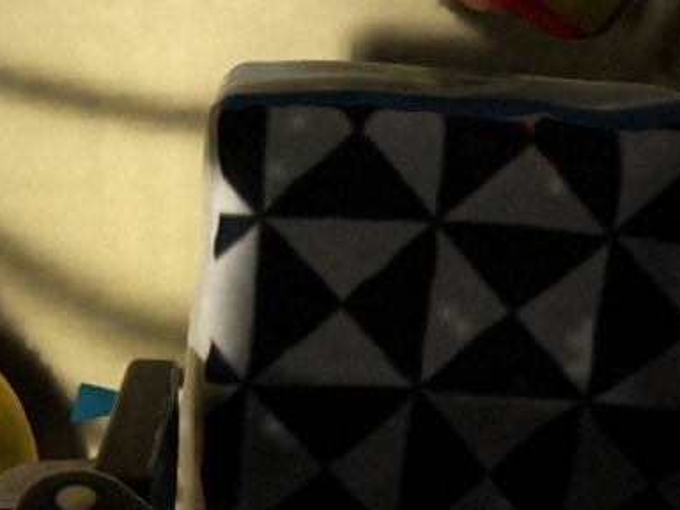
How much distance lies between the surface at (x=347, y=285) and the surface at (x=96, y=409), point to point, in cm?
8.2 cm
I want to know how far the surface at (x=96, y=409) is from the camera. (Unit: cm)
21.3 cm
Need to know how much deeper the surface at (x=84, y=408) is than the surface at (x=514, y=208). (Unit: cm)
6.1 cm
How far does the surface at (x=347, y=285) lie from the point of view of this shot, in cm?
15.3 cm
